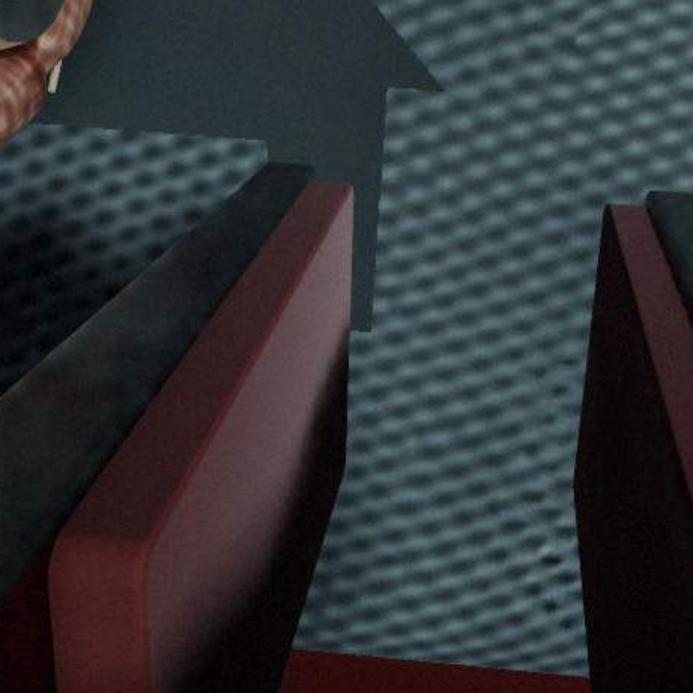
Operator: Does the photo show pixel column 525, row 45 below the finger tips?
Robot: no
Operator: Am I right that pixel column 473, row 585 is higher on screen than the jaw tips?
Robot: no
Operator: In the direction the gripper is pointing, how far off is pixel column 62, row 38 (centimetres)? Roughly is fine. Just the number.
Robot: 7
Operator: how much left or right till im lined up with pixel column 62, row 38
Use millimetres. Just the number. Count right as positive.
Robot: -61
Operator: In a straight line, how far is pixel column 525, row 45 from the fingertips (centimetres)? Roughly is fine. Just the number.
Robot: 9
